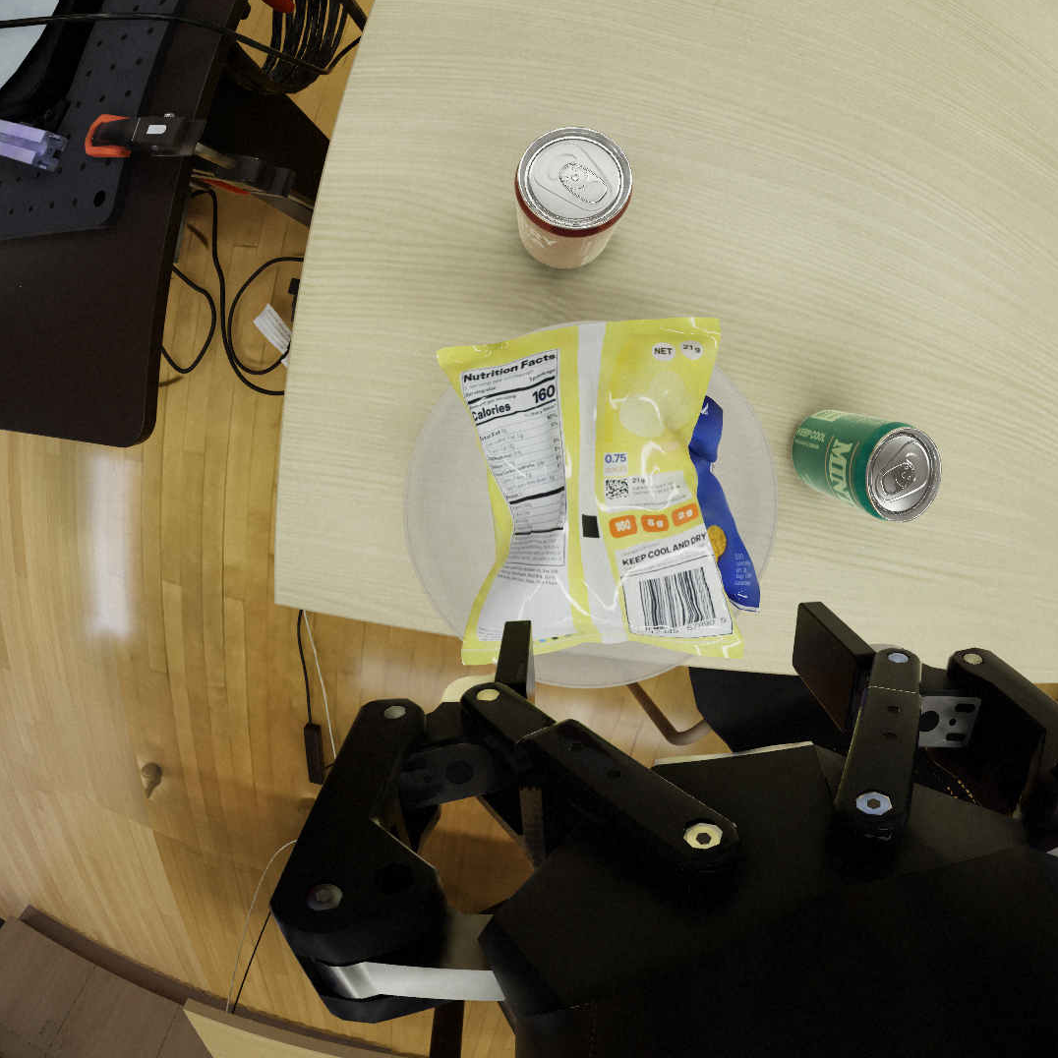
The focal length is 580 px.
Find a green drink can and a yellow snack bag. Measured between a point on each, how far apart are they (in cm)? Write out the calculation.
Green drink can: at (873, 452), depth ≈ 27.8 cm
Yellow snack bag: at (592, 502), depth ≈ 24.1 cm
Difference in the image plane ≈ 15.5 cm
Depth difference = 27.8 − 24.1 = 3.7 cm
Distance = √(difference in the image plane² + depth difference²) = √(15.5² + 3.7²) = 15.9 cm
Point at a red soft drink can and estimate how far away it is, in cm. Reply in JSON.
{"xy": [586, 205], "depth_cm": 24.4}
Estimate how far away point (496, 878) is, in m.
1.372
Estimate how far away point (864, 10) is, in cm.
29.3
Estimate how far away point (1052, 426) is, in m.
0.388
